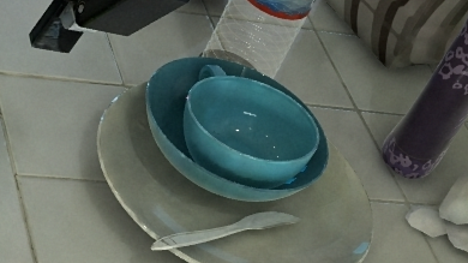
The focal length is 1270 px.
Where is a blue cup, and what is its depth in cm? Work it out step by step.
Position in the image: (269, 136)
Opposite edges: (184, 110), (314, 153)
Span in pixels = sqrt((314 - 184)**2 + (153 - 110)**2) = 137 px
Actual span ~ 9.8 cm
Distance = focal length * actual span / span in pixels = 1270 * 9.8 / 137 = 90.8 cm
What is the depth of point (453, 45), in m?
0.993
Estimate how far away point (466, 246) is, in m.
1.005
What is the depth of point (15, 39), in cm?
101.4
